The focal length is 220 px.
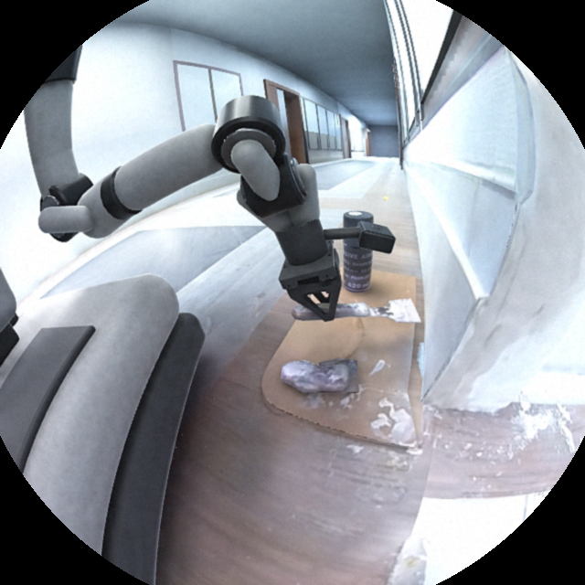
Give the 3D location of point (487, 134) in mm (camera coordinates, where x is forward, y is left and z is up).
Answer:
(114, -182, 147)

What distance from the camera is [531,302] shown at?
4.55 inches

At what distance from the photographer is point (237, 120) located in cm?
13.2

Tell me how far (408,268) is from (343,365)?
1.204 feet

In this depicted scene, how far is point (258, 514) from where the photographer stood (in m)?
0.161

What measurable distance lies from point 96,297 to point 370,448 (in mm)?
404

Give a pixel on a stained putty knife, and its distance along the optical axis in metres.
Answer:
[354,310], 0.318 metres

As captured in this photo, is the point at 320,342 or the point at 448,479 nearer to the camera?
the point at 448,479

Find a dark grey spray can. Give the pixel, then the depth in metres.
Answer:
(361, 257), 0.424 metres

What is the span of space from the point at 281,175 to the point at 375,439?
30.8 centimetres

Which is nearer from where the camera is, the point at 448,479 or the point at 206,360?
the point at 448,479

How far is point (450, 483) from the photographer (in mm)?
148

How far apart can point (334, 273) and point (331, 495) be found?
255mm

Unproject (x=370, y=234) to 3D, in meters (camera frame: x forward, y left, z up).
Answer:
(0.235, -0.087, 0.065)

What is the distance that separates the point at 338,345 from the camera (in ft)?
1.191

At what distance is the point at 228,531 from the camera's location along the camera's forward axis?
14.0 cm

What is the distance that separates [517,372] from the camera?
0.503 ft

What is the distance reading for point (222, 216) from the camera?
125.9cm

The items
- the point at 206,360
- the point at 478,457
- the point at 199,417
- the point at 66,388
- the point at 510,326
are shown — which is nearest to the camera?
the point at 66,388
